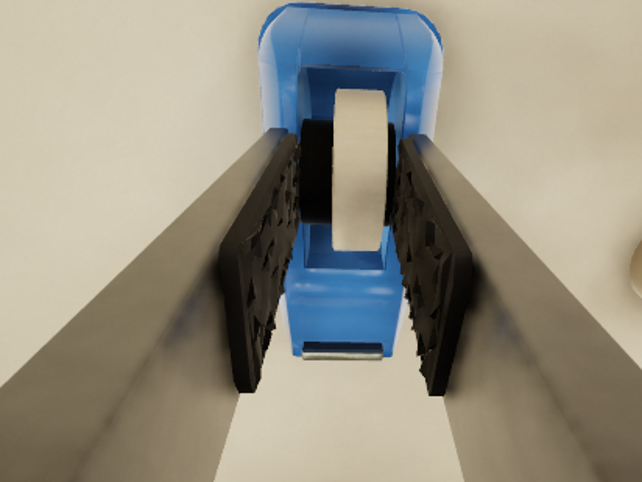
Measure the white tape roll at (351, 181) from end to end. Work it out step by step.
Actual size ≈ 3.8 cm
Edges: (359, 88), (359, 250)
Size in the image = 250 - 88 = 162 px
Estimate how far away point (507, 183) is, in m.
0.144
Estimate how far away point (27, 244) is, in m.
0.149
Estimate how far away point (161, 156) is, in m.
0.135
